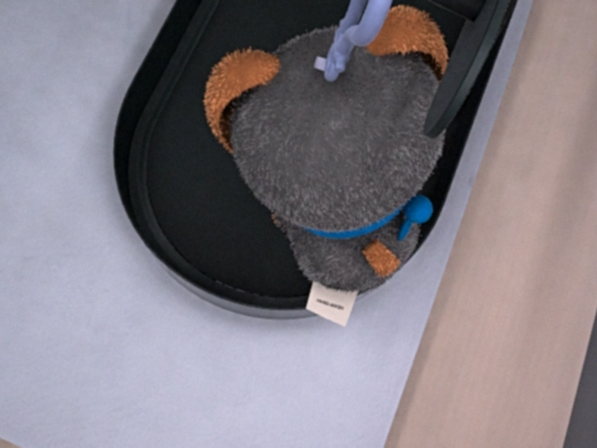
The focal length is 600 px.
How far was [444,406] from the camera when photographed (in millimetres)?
295

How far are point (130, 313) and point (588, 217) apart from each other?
24.4cm

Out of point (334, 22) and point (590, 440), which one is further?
point (590, 440)

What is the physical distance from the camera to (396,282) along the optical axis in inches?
11.33

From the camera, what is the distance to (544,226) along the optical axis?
1.065 feet

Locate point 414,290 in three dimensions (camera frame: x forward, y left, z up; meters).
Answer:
(0.287, -0.055, -0.032)

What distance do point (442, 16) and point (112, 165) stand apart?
19.2 centimetres

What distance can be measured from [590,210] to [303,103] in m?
0.234

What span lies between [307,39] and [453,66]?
0.063 meters

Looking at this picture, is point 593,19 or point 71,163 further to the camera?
point 593,19

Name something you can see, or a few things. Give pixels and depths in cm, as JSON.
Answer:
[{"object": "plush dog toy", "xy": [324, 184], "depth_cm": 16.2}]

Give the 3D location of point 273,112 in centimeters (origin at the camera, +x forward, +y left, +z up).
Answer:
(16.0, 0.7, 3.0)

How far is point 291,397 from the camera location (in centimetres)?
26.9

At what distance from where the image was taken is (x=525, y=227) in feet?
1.062

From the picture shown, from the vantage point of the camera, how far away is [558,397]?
0.986 feet

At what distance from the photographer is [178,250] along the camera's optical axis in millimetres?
280

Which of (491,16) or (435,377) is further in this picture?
(435,377)

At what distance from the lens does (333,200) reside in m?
0.166
